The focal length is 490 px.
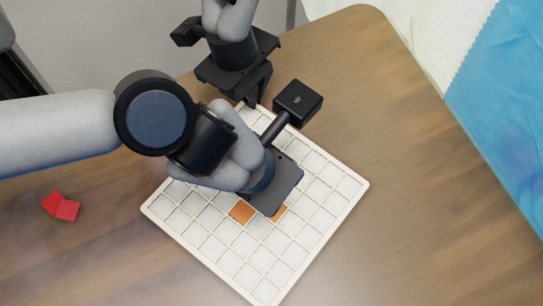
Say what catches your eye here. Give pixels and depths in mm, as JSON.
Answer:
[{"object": "red tile", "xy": [66, 213], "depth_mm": 641}, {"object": "orange square tile", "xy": [242, 207], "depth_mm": 643}]

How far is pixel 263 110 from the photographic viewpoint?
27.60 inches

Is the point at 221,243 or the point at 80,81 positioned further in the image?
the point at 80,81

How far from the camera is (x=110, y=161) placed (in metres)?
0.676

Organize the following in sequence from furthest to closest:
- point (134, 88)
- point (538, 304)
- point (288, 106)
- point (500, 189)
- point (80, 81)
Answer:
point (80, 81) > point (500, 189) > point (538, 304) > point (288, 106) > point (134, 88)

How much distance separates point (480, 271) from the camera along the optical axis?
62.0 centimetres

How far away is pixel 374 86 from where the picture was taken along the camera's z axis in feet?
2.388

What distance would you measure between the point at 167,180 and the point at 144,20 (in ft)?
3.865

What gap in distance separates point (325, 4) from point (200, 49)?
2.632ft

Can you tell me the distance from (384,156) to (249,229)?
213mm

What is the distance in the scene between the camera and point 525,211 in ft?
2.151

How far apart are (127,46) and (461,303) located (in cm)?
137.3

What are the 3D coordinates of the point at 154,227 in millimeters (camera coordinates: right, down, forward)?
(-152, 97, 639)

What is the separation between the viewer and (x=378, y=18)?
77.7 centimetres

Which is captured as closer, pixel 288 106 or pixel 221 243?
pixel 288 106

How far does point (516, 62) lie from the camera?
54.7 centimetres

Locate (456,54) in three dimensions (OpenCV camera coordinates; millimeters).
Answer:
(245, -130, 649)

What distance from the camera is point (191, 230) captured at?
634 mm
